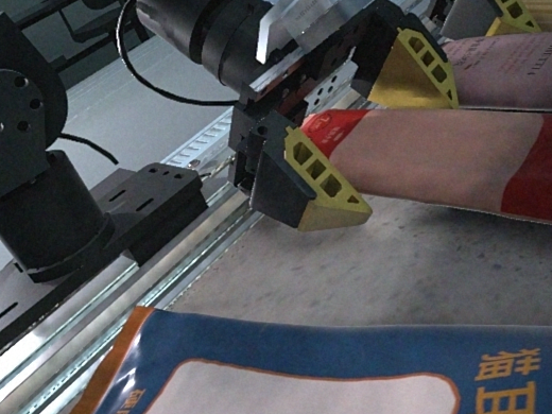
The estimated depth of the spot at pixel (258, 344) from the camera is 213 millimeters.
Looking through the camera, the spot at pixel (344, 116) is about 357 millimeters away.
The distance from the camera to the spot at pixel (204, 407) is 187 millimeters.
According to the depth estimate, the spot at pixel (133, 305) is 350 millimeters from the camera.
